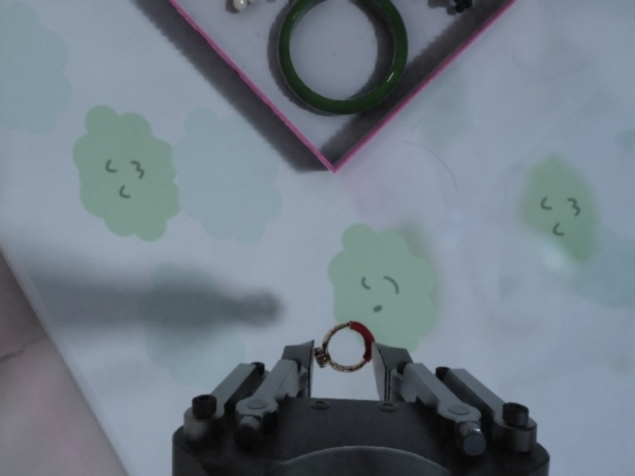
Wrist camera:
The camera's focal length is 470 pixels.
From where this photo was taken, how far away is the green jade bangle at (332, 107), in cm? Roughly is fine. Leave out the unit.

27

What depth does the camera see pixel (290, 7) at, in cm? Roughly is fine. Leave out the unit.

27

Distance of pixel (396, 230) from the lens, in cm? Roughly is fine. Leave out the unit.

29

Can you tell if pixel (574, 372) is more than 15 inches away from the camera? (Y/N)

N

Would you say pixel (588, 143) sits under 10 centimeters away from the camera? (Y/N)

N

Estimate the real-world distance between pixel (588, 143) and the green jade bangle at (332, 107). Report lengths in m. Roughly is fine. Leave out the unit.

0.16

